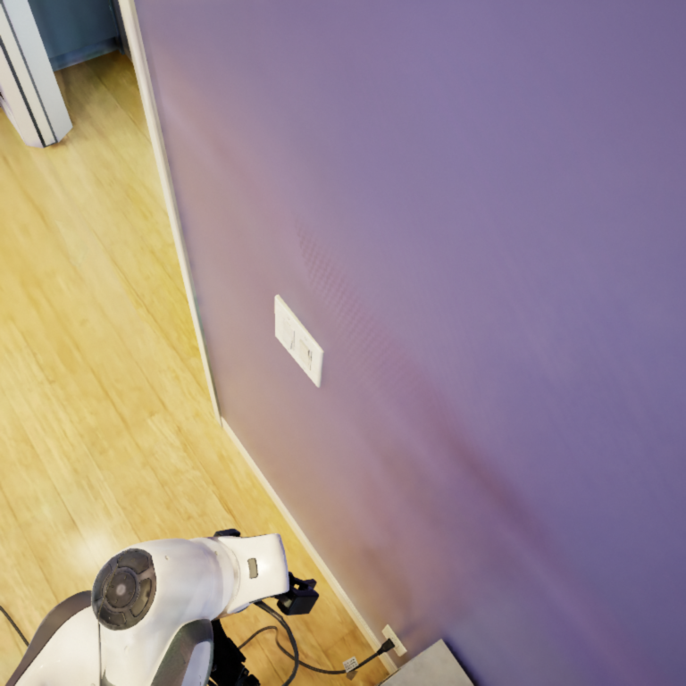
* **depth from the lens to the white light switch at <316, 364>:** 1.086 m
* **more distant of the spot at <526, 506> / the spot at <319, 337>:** the spot at <319, 337>
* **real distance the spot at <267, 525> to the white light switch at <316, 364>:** 1.176 m
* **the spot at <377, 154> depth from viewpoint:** 0.631 m
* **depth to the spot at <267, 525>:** 2.117 m
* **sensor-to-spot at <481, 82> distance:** 0.472 m
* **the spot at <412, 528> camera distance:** 1.116 m
